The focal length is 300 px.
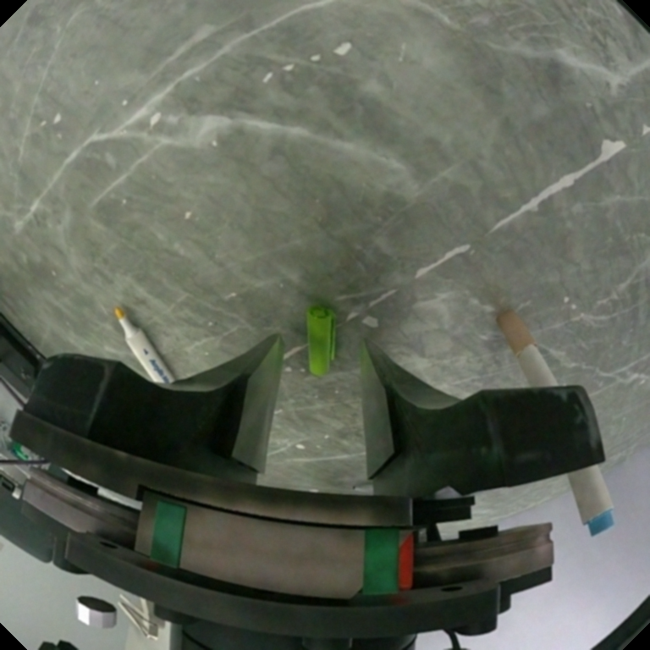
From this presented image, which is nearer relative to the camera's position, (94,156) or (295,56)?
(295,56)

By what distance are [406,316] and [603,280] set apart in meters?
0.133

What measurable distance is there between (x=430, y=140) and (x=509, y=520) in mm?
735

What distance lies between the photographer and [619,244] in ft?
0.375

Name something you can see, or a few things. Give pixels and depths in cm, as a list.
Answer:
- green pen cap [321,322]: 14.5 cm
- white pen [133,336]: 16.2 cm
- brown pen cap [510,321]: 14.2 cm

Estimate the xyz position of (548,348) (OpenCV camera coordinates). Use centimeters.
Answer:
(15.0, 1.6, 16.5)

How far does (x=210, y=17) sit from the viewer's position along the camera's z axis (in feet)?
0.227

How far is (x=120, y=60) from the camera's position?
0.247 ft

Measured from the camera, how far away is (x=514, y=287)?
0.460ft

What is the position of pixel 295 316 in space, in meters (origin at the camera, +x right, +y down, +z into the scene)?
(-0.015, -0.005, 0.159)

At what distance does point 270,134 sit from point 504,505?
22.13 inches

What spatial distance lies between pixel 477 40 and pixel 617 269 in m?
0.154

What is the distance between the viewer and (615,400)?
0.206 m

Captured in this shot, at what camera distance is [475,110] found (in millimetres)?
91

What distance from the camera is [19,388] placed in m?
0.237

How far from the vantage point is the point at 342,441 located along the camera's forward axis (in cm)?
23.5

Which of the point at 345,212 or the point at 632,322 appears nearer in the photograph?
the point at 345,212

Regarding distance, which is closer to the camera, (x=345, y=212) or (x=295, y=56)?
(x=295, y=56)
